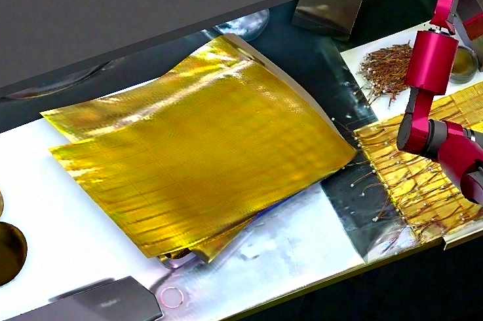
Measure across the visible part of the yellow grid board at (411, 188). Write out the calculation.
Physical span ≈ 25.1 cm
Opposite edges: (369, 124), (442, 235)
Apparent span = √((442 − 369)² + (235 − 124)²) = 133 px
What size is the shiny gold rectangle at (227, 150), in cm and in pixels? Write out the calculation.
Physical span ≈ 44.2 cm
Opposite edges: (99, 206), (317, 112)
Apparent span = √((317 − 99)² + (206 − 112)²) = 237 px
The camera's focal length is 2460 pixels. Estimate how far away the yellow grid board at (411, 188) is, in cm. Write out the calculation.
Distance from the camera = focal length × physical span ÷ apparent span = 2460 × 25.1 ÷ 133 = 464.3 cm
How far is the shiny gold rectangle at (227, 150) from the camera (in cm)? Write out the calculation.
Distance from the camera = focal length × physical span ÷ apparent span = 2460 × 44.2 ÷ 237 = 458.8 cm
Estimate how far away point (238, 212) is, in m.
4.293
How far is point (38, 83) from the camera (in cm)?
346.2
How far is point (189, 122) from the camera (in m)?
4.376
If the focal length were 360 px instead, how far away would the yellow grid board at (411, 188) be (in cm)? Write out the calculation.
Distance from the camera = focal length × physical span ÷ apparent span = 360 × 25.1 ÷ 133 = 67.9 cm
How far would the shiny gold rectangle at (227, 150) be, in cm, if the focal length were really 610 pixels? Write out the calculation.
Distance from the camera = focal length × physical span ÷ apparent span = 610 × 44.2 ÷ 237 = 113.8 cm
